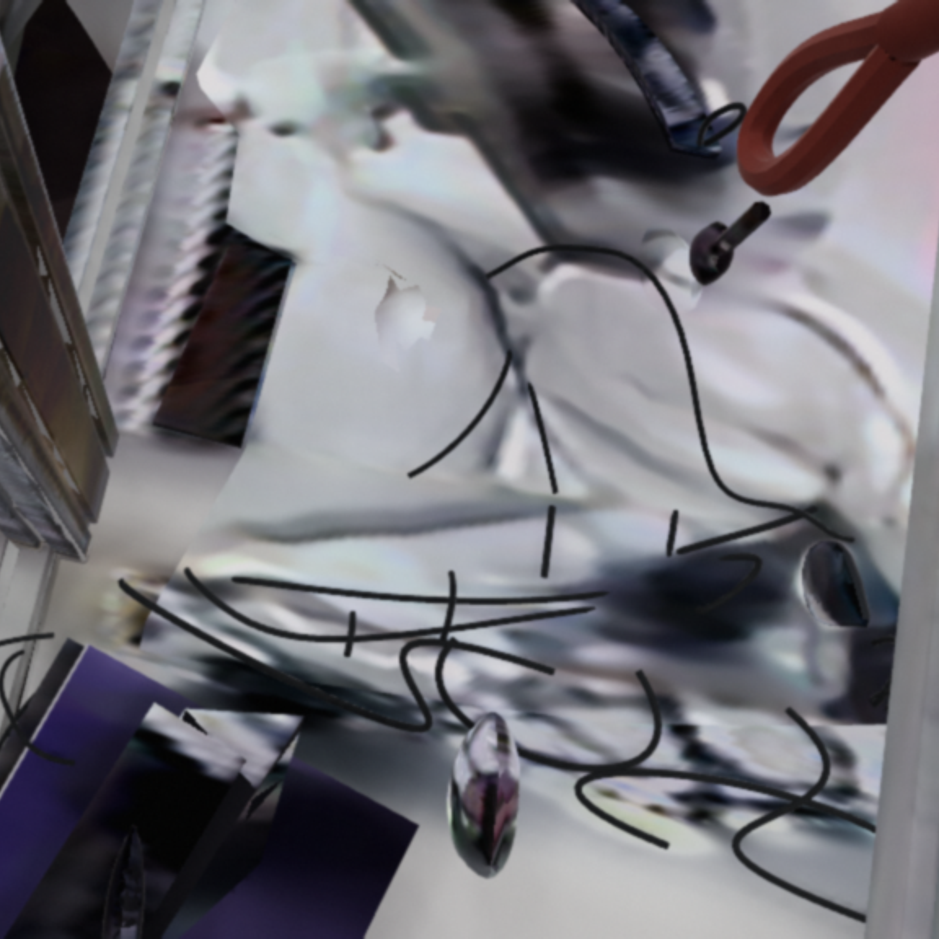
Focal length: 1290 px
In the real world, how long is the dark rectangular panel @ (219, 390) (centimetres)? 11.4 centimetres
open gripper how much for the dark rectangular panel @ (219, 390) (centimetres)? 4.2 centimetres
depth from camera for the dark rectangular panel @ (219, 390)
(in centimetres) 71.0 centimetres
